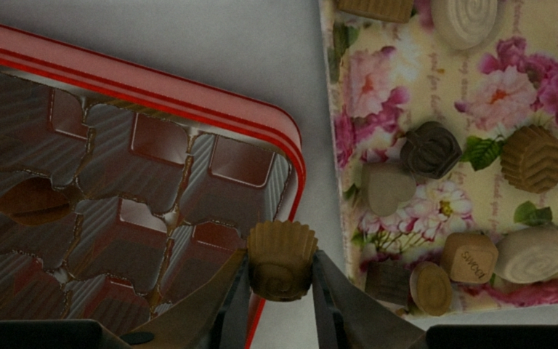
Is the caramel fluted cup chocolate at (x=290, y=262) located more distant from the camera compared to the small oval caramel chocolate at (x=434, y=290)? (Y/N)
N.
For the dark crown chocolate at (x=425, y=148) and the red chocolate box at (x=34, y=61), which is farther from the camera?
The dark crown chocolate.
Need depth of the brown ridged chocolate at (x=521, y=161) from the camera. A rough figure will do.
~8 inches.
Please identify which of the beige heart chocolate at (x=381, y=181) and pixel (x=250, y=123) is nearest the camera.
Pixel (x=250, y=123).
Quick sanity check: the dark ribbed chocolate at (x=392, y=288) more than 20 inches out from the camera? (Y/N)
N.
